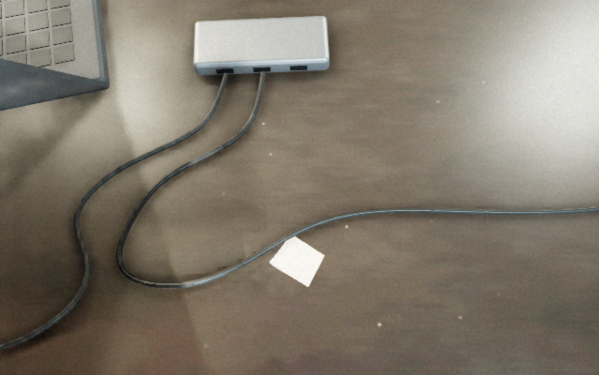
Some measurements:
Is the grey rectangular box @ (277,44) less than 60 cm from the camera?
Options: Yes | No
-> Yes
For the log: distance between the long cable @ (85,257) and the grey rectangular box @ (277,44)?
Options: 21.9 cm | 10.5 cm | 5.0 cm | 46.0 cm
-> 21.9 cm
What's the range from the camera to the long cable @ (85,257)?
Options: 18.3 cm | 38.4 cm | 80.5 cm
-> 38.4 cm
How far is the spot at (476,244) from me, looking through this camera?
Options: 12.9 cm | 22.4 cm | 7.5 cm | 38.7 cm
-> 38.7 cm
